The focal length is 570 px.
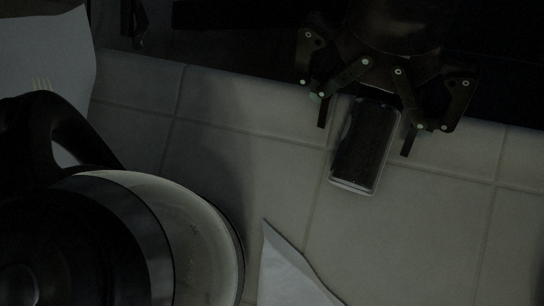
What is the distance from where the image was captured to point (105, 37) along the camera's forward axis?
1.634 meters

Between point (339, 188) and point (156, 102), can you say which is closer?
point (339, 188)

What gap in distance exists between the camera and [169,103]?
56.9 cm

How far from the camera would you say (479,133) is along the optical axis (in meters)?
0.510

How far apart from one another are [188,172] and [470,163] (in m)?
0.263

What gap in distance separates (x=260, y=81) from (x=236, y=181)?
0.099 meters

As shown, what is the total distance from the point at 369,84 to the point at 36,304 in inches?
11.36

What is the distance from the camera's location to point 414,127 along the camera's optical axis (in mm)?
467

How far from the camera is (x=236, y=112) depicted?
555 mm

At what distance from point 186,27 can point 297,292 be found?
1.107 m

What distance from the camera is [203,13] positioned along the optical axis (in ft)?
4.829

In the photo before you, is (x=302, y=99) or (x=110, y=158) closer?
(x=110, y=158)

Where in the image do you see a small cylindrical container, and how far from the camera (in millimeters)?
(356, 168), 485 millimeters

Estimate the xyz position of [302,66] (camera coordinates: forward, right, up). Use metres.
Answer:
(0.468, 0.025, 0.071)

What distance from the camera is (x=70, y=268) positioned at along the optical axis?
0.298m

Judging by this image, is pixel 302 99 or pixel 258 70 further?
pixel 258 70

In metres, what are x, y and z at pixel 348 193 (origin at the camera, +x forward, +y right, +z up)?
(0.526, 0.071, -0.037)

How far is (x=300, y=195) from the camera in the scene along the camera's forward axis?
0.533 metres
